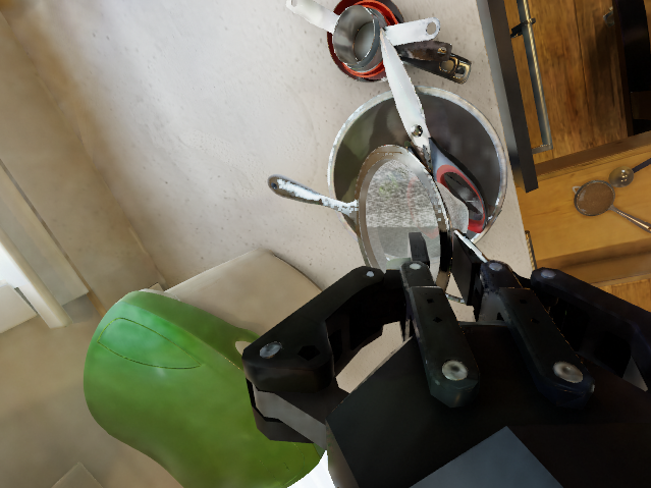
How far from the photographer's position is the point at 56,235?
0.539 metres

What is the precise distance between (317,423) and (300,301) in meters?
0.401

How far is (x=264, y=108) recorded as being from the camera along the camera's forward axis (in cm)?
44.9

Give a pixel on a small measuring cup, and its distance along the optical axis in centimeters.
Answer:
(351,30), 34.0 centimeters

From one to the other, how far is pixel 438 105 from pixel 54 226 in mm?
562

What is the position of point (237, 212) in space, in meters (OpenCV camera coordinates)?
(-0.125, -0.052, 0.536)

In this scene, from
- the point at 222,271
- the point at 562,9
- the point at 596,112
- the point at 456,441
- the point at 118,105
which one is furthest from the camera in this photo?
the point at 596,112

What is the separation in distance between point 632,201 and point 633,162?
0.268ft

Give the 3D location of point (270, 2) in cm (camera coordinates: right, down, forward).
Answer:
(-5.7, -29.4, 39.2)

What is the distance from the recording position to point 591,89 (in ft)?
3.010

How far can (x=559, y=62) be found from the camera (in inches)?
36.56

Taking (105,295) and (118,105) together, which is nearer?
(118,105)

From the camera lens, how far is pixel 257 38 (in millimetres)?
415

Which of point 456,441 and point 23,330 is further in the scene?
point 23,330

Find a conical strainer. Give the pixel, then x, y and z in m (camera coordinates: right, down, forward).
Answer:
(397,194), at (0.054, -0.035, 0.211)

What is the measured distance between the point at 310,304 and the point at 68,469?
0.590 metres

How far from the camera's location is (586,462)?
3.1cm

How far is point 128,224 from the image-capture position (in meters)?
0.628

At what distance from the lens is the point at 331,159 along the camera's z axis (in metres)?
0.359
